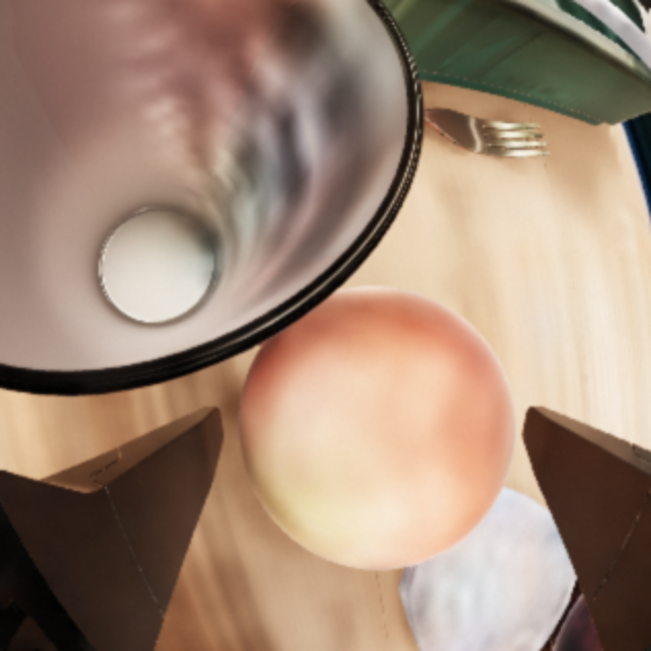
**Question:** Which of the two, the metal fork at pixel [479, 142] or point [187, 598], is further from the camera?
**Answer:** The metal fork at pixel [479, 142] sits farther back.

**Question:** Which of the two, the dark cup at pixel [44, 134] or point [541, 276], is further from the camera?
**Answer:** Point [541, 276] sits farther back.

**Question:** Which of the two, point [452, 52] or point [220, 111], is further from the camera?
**Answer:** Point [452, 52] sits farther back.

**Question:** depth of point [428, 150]
I need it in m.
**Answer:** Depth: 0.174 m.

**Question:** How much distance separates the camera from point [465, 253], in m?
**Answer:** 0.174 m or so.

**Question:** what is distance of point [422, 179] to the camera
I need it in m.
**Answer:** Estimated at 0.170 m.

**Question:** Report the point-to-point distance between the dark cup at pixel [44, 134] and the metal fork at pixel [479, 142]. I need it in m.
**Answer:** Around 0.186 m, point to point.

